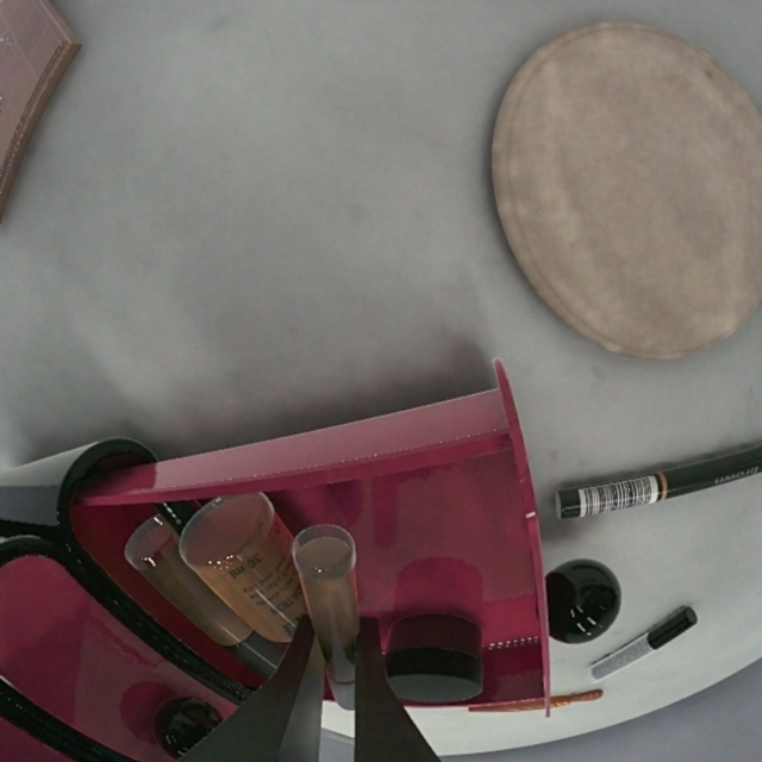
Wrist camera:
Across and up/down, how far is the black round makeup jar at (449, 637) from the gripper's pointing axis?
The sideways and vertical offset from the gripper's axis to the black round makeup jar at (449, 637) is 42 mm to the right and 31 mm down.

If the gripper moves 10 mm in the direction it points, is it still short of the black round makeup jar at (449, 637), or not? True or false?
true

